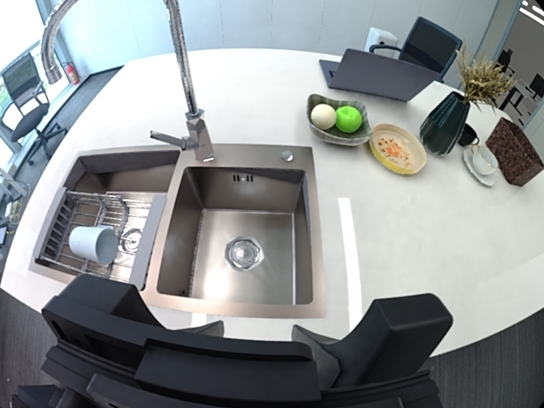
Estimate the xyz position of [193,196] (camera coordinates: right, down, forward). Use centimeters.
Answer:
(-21.7, -2.2, 62.2)

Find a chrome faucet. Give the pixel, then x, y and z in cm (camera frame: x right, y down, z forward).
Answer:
[54,70], at (-27.8, -17.4, 17.0)

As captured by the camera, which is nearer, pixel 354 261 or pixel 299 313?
pixel 299 313

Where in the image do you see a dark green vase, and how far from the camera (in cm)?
(446, 120), 50.9 cm

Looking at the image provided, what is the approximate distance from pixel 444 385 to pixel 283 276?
1.366 meters

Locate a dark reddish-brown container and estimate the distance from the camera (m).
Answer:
[510,142], 0.553 m

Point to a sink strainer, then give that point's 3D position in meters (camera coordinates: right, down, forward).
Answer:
(239, 252), at (-0.092, 0.137, 0.644)

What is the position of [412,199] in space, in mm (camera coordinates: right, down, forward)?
(358, -13, 522)

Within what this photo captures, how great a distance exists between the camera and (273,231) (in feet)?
2.239

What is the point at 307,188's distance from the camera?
52.0cm

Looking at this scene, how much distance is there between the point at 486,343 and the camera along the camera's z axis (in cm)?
91.9

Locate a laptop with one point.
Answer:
(413, 78)

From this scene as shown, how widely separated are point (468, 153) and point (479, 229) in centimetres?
32.0

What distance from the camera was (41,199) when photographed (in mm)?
474

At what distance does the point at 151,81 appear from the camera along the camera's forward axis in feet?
2.557

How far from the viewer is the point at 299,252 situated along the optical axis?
591 mm

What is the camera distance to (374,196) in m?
0.520

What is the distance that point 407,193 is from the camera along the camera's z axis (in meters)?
0.530

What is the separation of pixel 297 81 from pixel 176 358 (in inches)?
34.93

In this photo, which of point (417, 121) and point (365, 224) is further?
point (417, 121)

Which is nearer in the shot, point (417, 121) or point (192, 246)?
point (192, 246)

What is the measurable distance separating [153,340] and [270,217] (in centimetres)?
67.5

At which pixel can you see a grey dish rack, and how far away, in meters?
(135, 278), 0.391 meters
